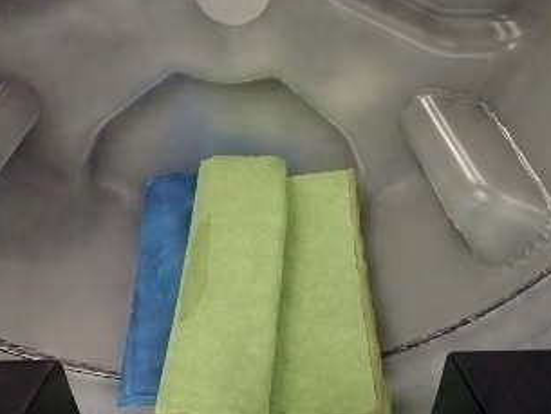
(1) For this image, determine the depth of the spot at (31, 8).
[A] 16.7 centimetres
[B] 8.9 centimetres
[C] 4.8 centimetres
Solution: A
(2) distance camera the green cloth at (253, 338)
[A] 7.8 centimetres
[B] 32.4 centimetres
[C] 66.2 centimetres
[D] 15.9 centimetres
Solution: D
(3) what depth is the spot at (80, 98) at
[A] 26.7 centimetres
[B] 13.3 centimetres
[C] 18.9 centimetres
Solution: C
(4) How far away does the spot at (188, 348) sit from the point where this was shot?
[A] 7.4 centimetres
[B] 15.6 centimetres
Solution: B
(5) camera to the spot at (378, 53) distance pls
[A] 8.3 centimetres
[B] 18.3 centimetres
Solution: B
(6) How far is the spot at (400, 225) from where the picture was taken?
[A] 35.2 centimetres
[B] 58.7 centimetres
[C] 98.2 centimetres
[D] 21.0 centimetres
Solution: D
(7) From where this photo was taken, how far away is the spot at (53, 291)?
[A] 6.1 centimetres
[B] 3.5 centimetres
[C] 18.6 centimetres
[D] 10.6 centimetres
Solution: C
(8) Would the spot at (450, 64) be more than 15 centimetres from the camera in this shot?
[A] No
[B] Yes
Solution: B
